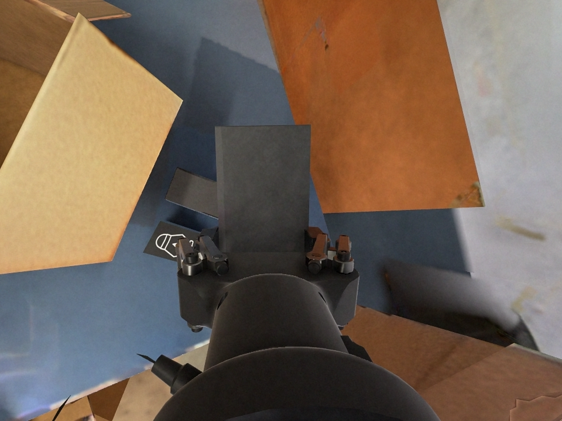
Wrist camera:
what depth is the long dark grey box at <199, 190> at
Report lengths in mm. The camera is 494 mm from the long dark grey box at <199, 190>.
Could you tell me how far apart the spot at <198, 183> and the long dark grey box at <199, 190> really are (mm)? Estimated: 16 mm.
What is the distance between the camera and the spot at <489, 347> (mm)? 474 mm, roughly.
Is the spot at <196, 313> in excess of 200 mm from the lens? no
